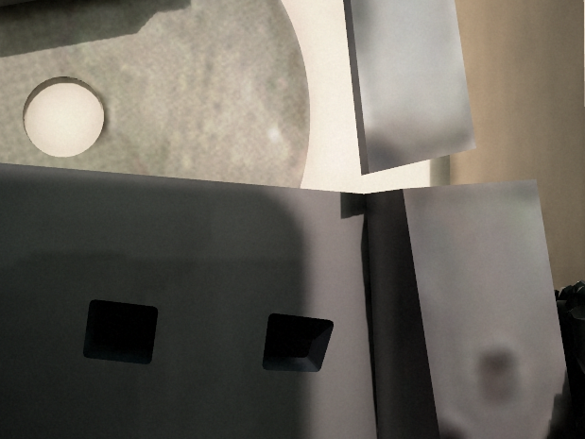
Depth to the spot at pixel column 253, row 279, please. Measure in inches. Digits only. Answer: 3.0
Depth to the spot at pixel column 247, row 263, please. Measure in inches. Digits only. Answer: 3.0
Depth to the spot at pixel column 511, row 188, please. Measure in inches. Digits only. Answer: 2.6
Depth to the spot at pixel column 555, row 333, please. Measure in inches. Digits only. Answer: 2.6
